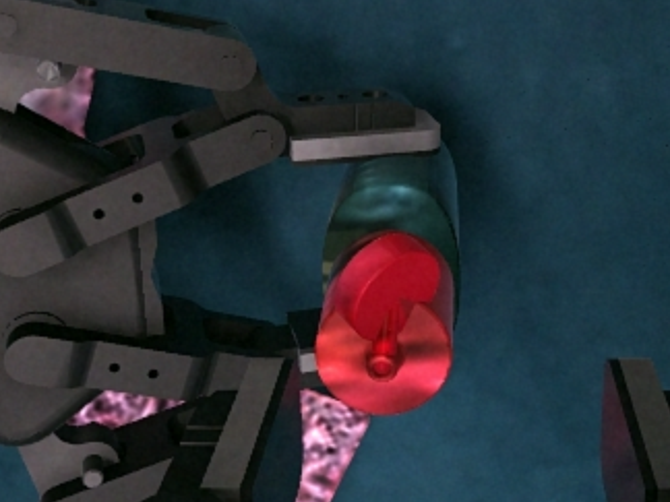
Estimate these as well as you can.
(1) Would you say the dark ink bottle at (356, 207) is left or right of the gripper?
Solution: left
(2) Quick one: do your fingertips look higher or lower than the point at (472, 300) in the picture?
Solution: lower
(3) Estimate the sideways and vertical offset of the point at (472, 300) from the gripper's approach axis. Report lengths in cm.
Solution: right: 0.5 cm, down: 5.5 cm
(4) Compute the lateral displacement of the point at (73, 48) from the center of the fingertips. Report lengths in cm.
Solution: left: 8.2 cm
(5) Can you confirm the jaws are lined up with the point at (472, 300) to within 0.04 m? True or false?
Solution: false
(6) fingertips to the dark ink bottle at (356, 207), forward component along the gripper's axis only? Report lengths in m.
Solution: 0.084 m
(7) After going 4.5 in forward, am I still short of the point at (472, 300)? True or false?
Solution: true
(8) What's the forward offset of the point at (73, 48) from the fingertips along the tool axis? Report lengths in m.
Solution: 0.084 m
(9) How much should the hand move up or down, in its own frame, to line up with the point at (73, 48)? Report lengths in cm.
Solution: up: 4.1 cm
